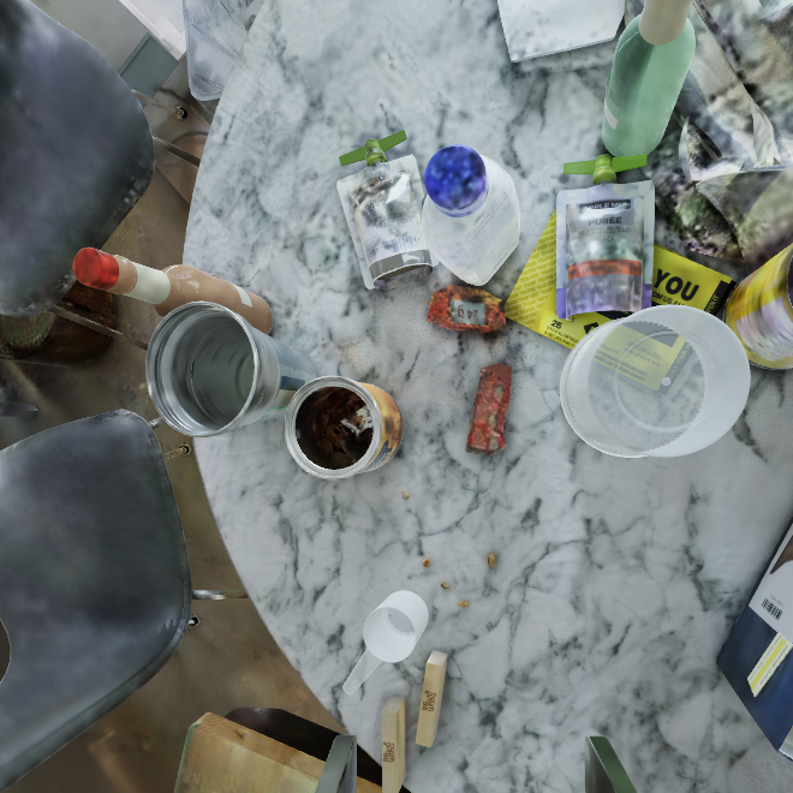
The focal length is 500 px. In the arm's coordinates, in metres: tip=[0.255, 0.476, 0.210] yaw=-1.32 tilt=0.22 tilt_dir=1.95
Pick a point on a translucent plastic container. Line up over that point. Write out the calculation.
Translucent plastic container: pixel (689, 401)
Going straight down, the gripper lands at: (521, 547)
Offset right in the image ≈ 0.100 m
Offset up in the image ≈ 0.122 m
Image right, in the arm's axes = (cos(yaw), sin(yaw)) = (cos(-1.32), sin(-1.32)) = (0.248, -0.969)
Image up, in the arm's axes = (-sin(yaw), cos(yaw)) = (0.969, 0.248)
Move = offset right · image right + offset up · image up = 0.100 · (0.248, -0.969) + 0.122 · (0.969, 0.248) = (0.143, -0.067) m
Target = tip + move = (0.255, 0.476) + (0.143, -0.067) = (0.398, 0.409) m
Length of the move = √(0.143² + (-0.067)²) = 0.158 m
Lined up already (within 0.02 m)? 0.158 ≥ 0.02, so no
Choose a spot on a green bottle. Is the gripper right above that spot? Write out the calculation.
Green bottle: pixel (662, 47)
Going straight down, the gripper lands at: (521, 547)
Offset right in the image ≈ 0.088 m
Offset up in the image ≈ 0.336 m
Image right, in the arm's axes = (cos(yaw), sin(yaw)) = (cos(-1.32), sin(-1.32)) = (0.248, -0.969)
Image up, in the arm's axes = (-sin(yaw), cos(yaw)) = (0.969, 0.248)
Move = offset right · image right + offset up · image up = 0.088 · (0.248, -0.969) + 0.336 · (0.969, 0.248) = (0.347, -0.002) m
Target = tip + move = (0.255, 0.476) + (0.347, -0.002) = (0.602, 0.474) m
Length of the move = √(0.347² + (-0.002)²) = 0.347 m
Lined up (within 0.02 m)? 0.347 ≥ 0.02, so no
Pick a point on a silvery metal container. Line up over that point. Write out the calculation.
Silvery metal container: pixel (258, 382)
Going straight down, the gripper lands at: (521, 547)
Offset right in the image ≈ -0.180 m
Offset up in the image ≈ 0.138 m
Image right, in the arm's axes = (cos(yaw), sin(yaw)) = (cos(-1.32), sin(-1.32)) = (0.248, -0.969)
Image up, in the arm's axes = (-sin(yaw), cos(yaw)) = (0.969, 0.248)
Move = offset right · image right + offset up · image up = -0.180 · (0.248, -0.969) + 0.138 · (0.969, 0.248) = (0.089, 0.209) m
Target = tip + move = (0.255, 0.476) + (0.089, 0.209) = (0.344, 0.685) m
Length of the move = √(0.089² + 0.209²) = 0.227 m
Lined up already (within 0.02 m)? 0.227 ≥ 0.02, so no
